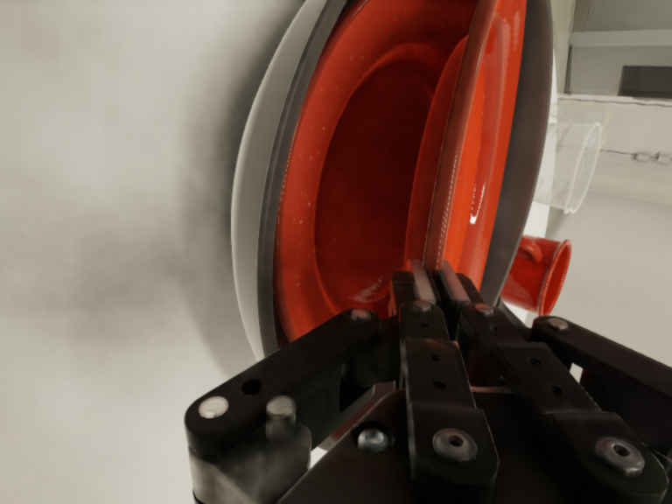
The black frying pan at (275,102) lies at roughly 0.14 m from the camera.
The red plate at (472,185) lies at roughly 0.34 m from the camera.
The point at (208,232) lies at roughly 0.20 m from the camera.
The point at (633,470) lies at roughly 0.06 m from the camera.
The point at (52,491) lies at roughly 0.17 m from the camera.
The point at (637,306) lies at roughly 1.19 m from the camera.
